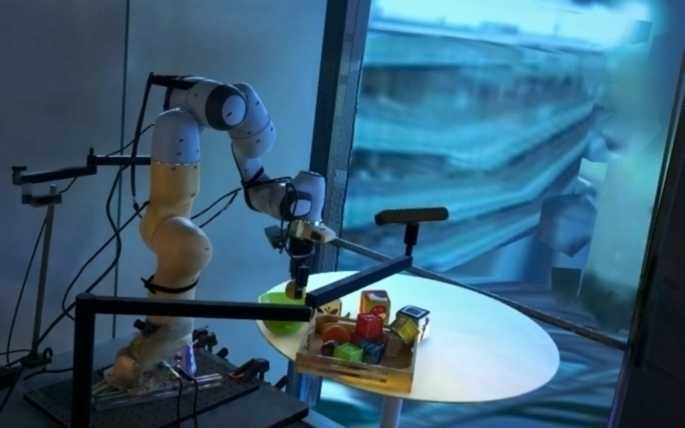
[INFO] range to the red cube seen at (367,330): 2.09 m
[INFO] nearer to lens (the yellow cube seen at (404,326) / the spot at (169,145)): the spot at (169,145)
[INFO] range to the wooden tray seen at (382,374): 1.96 m
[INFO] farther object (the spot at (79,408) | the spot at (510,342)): the spot at (510,342)
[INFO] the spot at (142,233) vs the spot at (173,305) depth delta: 0.49 m
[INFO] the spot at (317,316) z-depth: 2.22 m
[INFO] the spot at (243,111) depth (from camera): 1.76 m
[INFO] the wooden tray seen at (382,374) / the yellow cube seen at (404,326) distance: 0.22 m
